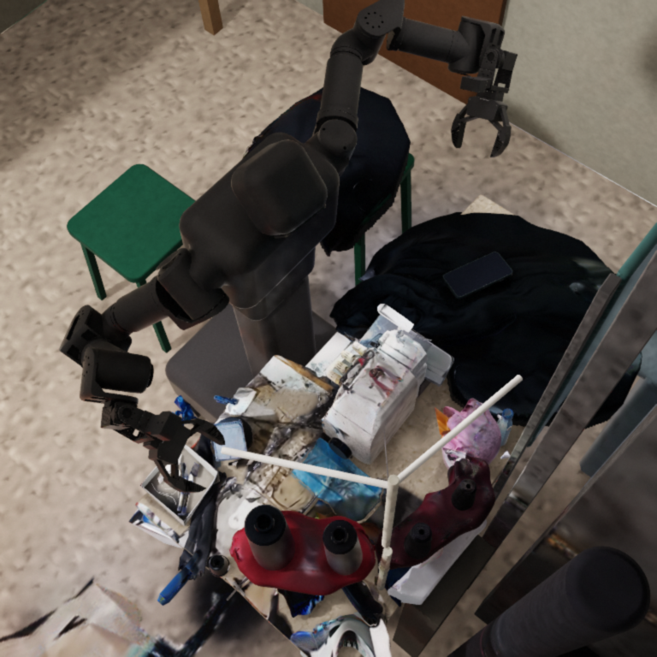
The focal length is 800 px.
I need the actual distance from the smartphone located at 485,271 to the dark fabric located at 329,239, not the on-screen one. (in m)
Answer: roughly 0.62 m
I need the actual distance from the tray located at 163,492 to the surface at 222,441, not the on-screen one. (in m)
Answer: roughly 0.26 m
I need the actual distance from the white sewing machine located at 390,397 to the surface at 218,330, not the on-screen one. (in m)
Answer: roughly 1.02 m
